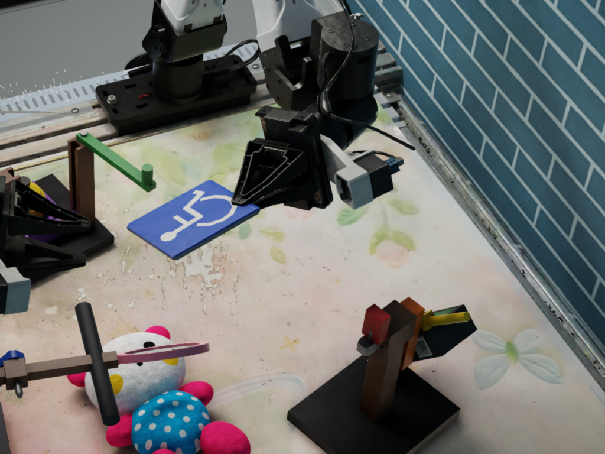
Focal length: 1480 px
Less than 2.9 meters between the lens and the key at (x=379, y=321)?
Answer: Yes.
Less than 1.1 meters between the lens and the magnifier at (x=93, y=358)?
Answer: No.
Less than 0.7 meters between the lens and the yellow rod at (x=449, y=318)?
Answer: No.
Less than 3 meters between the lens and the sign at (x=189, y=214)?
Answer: Yes.
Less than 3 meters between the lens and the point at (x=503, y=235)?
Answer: Yes.
